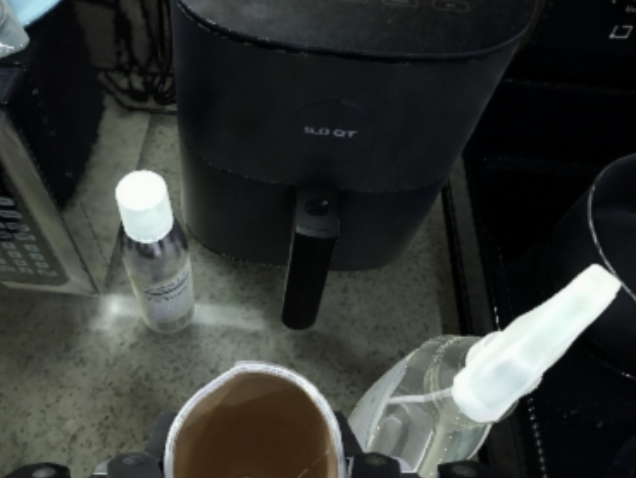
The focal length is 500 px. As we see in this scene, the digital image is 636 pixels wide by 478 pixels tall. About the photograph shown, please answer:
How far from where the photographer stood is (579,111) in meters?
0.562

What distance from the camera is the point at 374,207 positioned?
0.437m

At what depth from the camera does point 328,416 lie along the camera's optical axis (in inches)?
5.31

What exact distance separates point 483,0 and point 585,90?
253 mm

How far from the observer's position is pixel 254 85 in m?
0.325

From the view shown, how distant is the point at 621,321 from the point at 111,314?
17.42 inches

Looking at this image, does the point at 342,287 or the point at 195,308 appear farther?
the point at 342,287

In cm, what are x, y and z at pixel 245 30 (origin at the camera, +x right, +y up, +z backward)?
(-4.6, 12.8, -29.5)

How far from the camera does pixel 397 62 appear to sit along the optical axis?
1.016 ft

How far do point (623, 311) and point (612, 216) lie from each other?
0.163 metres

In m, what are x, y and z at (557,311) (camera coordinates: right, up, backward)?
(0.104, -0.031, -0.248)

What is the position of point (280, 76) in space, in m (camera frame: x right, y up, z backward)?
(-0.027, 0.105, -0.317)

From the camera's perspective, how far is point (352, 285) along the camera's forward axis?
0.547m

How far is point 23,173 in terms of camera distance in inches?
11.76

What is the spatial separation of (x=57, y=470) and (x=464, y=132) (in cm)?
35.1

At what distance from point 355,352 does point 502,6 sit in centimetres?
32.5

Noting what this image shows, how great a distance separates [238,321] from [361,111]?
10.20 inches

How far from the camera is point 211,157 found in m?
0.399

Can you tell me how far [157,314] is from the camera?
17.31 inches
